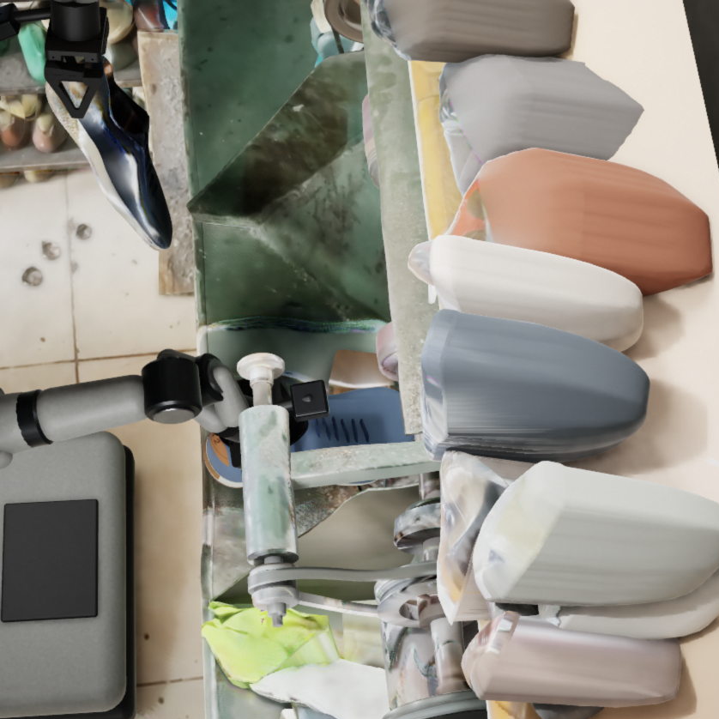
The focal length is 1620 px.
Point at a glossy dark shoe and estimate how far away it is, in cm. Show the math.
Location: (124, 129)
Opposite edges: (93, 173), (148, 139)
Apparent size = √((148 - 93)² + (173 - 139)²) = 65 px
True size ≈ 8.1 cm
Distance = focal length × true size / apparent size = 1620 × 8.1 / 65 = 201.9 cm
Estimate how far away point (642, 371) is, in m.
1.443
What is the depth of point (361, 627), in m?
2.024
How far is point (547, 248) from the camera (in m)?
1.514
